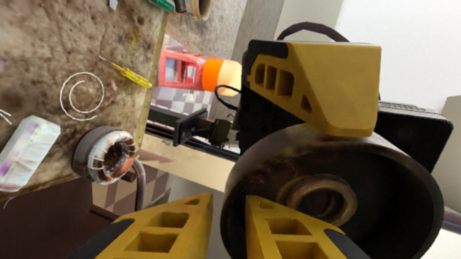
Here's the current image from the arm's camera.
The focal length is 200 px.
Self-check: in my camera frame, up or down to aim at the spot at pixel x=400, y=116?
Up
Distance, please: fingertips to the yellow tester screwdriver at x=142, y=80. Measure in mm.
Around 340 millimetres
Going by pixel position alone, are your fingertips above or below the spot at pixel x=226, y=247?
Above
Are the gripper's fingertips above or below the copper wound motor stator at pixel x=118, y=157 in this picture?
Below
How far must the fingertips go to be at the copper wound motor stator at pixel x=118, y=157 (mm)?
Around 309 millimetres
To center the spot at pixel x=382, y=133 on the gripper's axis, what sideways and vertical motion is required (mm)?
100 millimetres right / 12 millimetres up
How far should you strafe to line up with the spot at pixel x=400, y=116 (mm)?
105 millimetres right
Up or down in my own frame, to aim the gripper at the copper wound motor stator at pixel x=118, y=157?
Down
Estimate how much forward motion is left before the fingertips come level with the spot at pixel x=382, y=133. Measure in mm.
Around 53 millimetres
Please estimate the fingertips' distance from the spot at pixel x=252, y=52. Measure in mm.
Around 77 millimetres
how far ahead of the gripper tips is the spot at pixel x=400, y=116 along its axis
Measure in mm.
Around 51 millimetres
